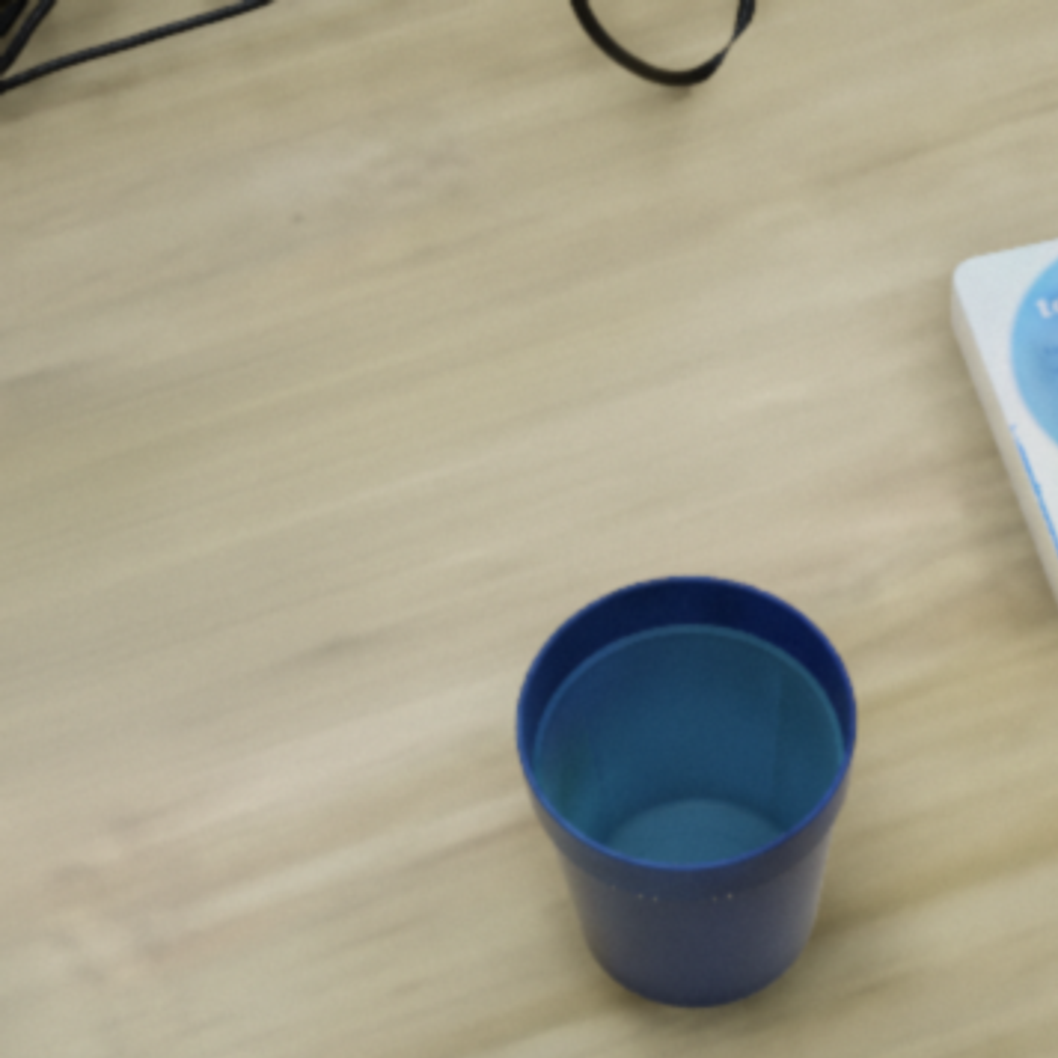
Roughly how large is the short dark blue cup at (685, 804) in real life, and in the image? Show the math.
True span ≈ 10.1 cm
Endpoints: (685, 576), (685, 1007)
Span in the image = 1007 - 576 = 431 px
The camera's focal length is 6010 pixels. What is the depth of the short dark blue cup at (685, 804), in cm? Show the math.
Depth = focal length * true span / span in the image = 6010 * 10.1 / 431 = 140.8 cm
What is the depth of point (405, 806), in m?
1.399
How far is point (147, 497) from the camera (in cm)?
144.4
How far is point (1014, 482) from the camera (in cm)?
144.3
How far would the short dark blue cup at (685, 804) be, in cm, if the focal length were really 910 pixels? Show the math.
Depth = focal length * true span / span in the image = 910 * 10.1 / 431 = 21.3 cm
